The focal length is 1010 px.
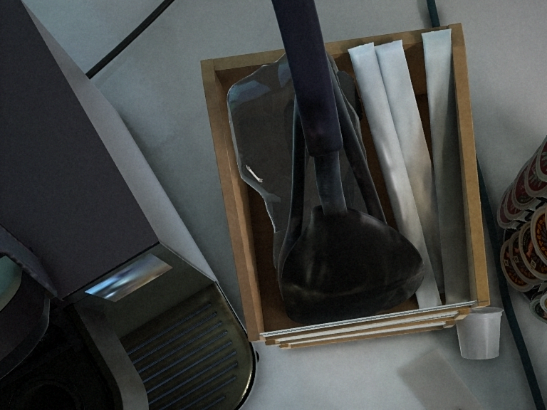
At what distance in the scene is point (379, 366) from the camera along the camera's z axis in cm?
100.8

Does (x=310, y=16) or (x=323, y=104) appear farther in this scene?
(x=323, y=104)

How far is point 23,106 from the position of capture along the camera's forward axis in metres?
0.74

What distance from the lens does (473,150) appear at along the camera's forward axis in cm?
66.0

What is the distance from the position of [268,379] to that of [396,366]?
0.13 metres

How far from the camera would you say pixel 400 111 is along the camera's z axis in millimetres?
661

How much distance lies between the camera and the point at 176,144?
1062mm

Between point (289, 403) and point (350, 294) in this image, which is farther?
point (289, 403)

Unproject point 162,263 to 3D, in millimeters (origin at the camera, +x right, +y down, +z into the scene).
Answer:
(-86, 45, 781)

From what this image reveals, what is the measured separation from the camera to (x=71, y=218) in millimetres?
722

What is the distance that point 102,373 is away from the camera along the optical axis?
73.5 centimetres

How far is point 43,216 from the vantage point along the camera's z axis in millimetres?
724

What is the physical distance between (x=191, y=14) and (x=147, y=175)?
0.754 feet

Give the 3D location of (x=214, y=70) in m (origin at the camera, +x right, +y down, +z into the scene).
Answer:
(-0.038, -0.087, 0.651)

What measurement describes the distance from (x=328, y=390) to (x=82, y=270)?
1.233 feet

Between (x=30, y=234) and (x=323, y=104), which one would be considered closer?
(x=323, y=104)

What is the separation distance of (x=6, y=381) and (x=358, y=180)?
303 mm

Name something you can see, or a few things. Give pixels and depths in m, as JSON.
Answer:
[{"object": "dark cable", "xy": [483, 203], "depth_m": 1.012}, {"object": "wrapped chopsticks", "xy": [374, 97], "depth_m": 0.654}, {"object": "black serving utensil", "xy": [368, 271], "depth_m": 0.692}]
